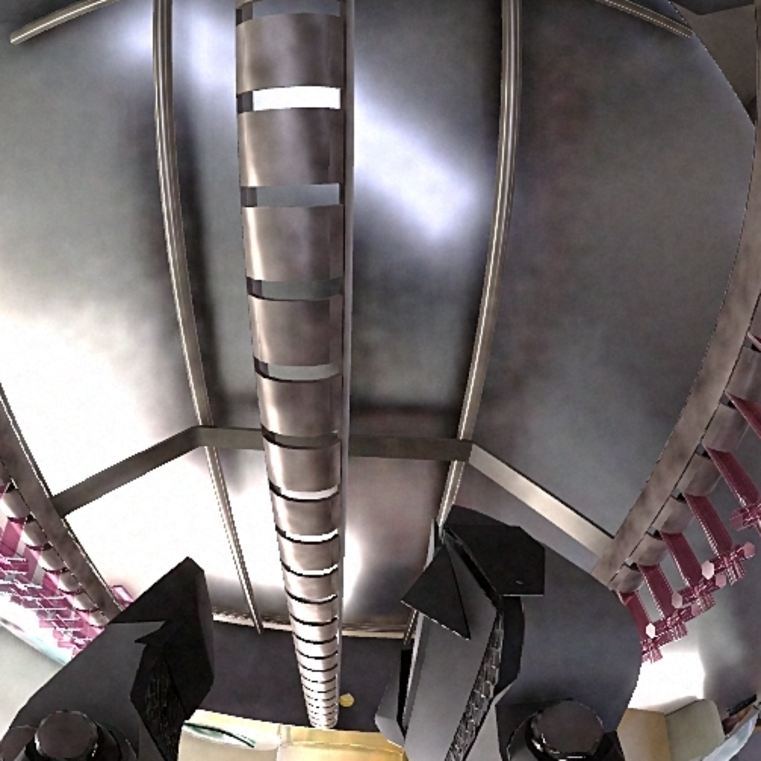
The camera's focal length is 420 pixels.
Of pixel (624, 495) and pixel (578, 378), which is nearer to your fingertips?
pixel (578, 378)
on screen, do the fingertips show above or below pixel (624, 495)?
below
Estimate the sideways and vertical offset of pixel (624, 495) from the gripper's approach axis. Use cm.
13.4 to the right; 1.3 down
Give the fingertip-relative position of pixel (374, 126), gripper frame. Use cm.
1.7 to the right; 10.8 up; 3.2 forward
